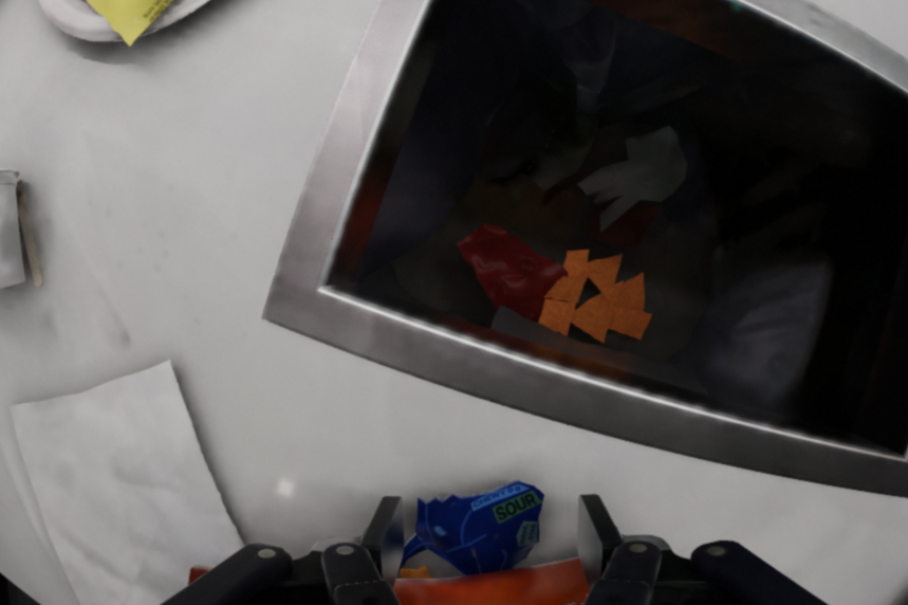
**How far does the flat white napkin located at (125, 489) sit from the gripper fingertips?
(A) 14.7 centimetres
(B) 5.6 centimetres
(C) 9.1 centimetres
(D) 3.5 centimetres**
A

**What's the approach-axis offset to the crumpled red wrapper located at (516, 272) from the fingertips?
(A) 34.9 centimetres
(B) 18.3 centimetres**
A

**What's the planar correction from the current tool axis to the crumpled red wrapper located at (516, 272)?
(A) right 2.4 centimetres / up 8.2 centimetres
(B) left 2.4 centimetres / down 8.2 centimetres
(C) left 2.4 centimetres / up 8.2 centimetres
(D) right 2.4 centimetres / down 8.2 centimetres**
A

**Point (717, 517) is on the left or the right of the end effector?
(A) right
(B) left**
A

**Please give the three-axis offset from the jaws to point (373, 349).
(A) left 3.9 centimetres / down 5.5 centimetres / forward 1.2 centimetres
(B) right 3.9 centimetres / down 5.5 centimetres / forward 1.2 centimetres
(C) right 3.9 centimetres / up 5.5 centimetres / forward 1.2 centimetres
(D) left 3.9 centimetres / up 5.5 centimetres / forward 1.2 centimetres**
D

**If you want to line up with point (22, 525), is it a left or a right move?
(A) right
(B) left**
B

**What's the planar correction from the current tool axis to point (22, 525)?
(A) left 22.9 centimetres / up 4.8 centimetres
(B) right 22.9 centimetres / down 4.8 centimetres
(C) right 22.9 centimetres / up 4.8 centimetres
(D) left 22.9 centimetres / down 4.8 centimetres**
D

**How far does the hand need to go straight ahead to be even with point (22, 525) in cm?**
1.1 centimetres

